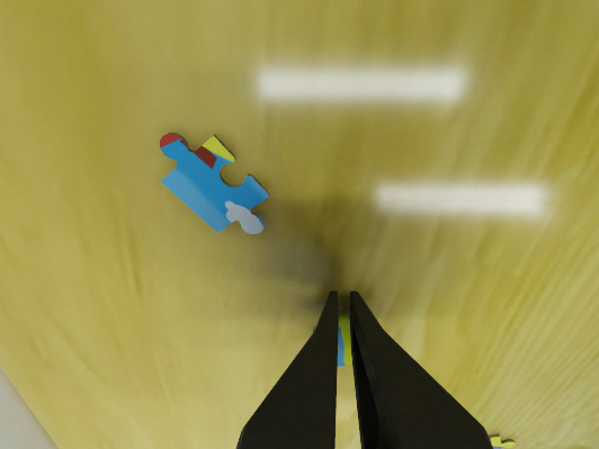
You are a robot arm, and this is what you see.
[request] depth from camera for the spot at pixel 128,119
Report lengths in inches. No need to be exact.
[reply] 4 in.
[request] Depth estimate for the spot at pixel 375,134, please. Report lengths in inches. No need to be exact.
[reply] 4 in.
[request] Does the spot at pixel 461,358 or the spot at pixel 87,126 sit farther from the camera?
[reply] The spot at pixel 461,358.
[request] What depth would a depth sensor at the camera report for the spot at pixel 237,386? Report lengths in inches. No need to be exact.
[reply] 8 in.
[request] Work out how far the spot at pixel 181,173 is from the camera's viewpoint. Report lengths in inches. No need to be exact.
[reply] 5 in.
